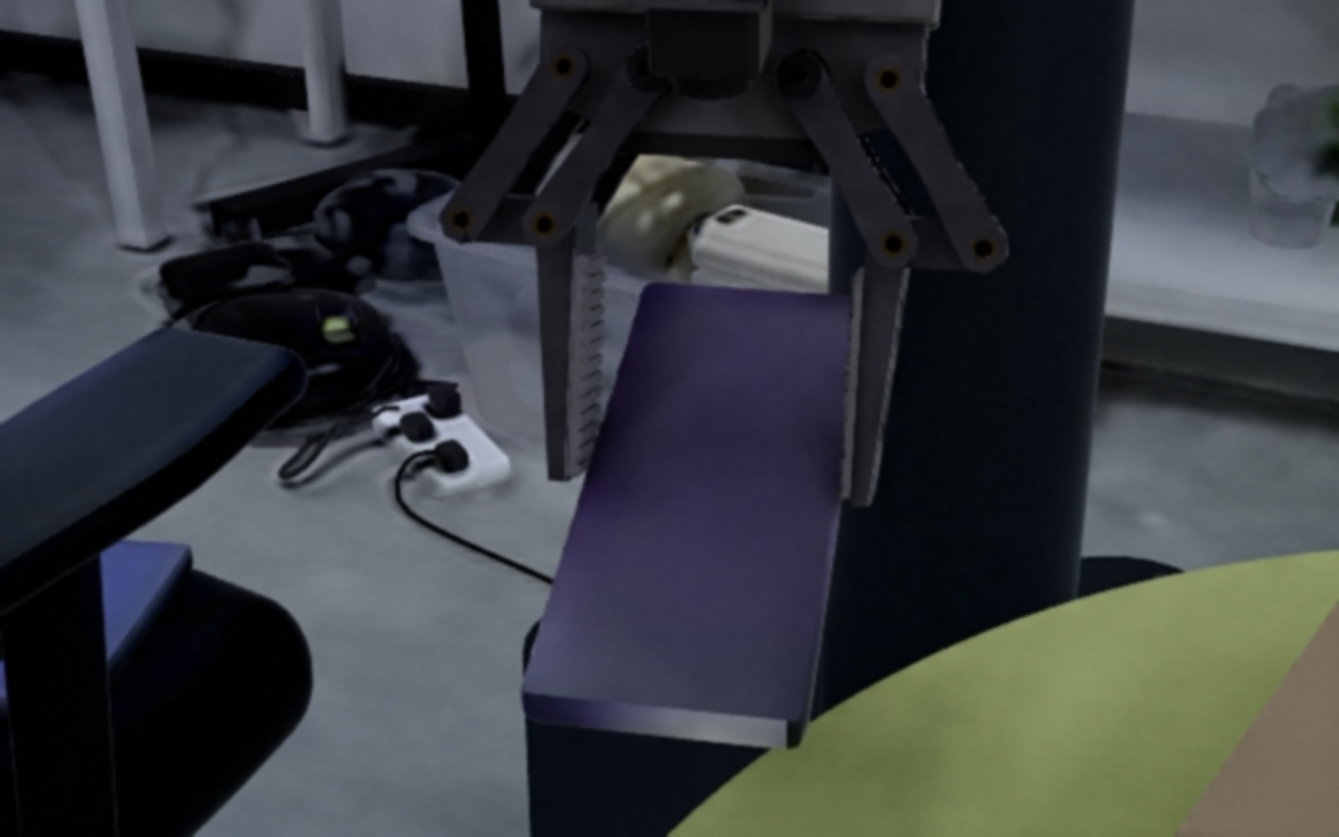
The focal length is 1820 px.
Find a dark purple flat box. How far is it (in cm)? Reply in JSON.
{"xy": [720, 647], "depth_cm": 40.0}
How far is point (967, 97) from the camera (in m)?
0.892
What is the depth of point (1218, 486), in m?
2.027
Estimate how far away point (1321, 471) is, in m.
2.051
